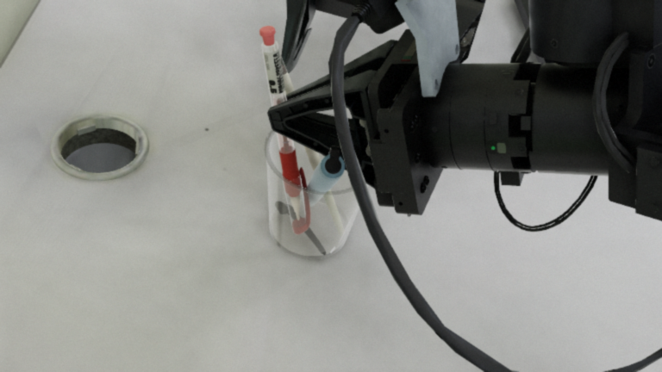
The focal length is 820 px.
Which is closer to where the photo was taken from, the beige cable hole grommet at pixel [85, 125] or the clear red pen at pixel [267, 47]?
clear red pen
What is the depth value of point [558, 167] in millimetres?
409
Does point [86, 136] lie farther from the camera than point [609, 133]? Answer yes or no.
Yes.
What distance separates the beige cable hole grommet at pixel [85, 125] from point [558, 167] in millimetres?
360
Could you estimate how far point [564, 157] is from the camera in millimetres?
401
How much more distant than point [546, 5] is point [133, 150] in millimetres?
254
